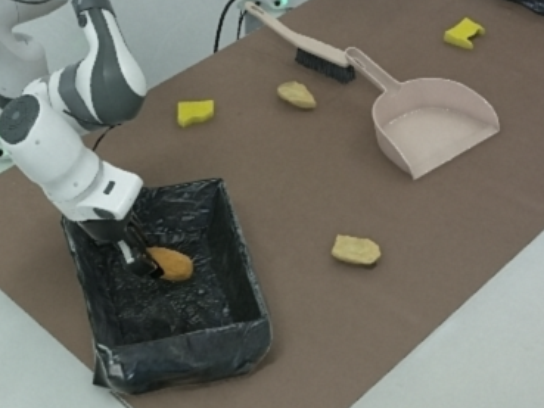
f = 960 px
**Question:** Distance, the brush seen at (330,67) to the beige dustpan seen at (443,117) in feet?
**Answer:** 0.8ft

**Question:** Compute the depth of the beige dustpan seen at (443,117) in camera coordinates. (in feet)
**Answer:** 6.0ft

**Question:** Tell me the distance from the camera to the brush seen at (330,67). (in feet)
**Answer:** 6.4ft

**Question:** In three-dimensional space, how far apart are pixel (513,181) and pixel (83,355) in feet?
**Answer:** 2.6ft

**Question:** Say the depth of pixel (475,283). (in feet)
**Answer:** 5.0ft

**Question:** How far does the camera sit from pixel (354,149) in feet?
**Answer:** 5.8ft

